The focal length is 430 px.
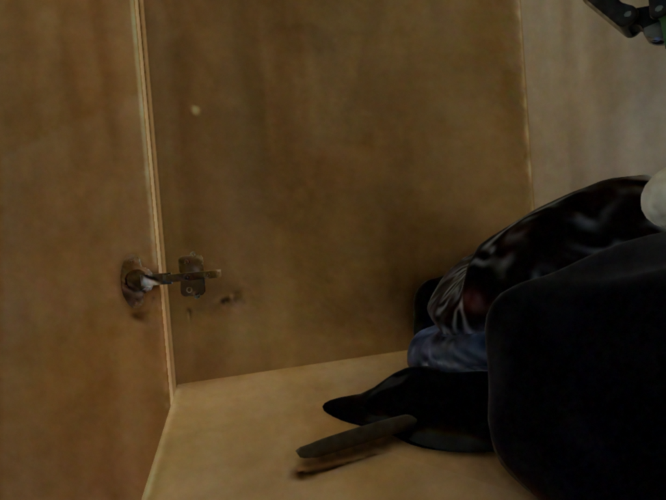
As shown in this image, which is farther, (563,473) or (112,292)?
(112,292)

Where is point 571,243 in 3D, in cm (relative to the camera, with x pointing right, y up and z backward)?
(18.2, 0.5, -33.1)

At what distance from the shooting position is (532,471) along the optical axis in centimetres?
24.0

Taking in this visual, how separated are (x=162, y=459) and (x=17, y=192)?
0.34 meters

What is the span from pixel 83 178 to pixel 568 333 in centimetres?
50.2

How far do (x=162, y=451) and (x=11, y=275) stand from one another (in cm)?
28.4

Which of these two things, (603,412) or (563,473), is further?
(563,473)

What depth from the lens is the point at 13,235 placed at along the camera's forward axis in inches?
18.71

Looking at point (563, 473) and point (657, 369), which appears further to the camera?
point (563, 473)

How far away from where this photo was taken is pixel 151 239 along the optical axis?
1.655 feet

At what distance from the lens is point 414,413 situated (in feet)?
1.16

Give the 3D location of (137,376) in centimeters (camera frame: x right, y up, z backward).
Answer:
(-22.7, -14.7, -50.3)

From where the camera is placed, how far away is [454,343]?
0.37 metres

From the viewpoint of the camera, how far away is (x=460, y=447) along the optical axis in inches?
12.22

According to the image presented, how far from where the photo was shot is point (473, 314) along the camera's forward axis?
1.160 ft

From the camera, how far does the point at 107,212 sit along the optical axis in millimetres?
494

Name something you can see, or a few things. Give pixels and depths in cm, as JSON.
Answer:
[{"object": "black cloth", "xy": [439, 424], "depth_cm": 32.8}]

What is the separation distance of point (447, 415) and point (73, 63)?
0.53 m
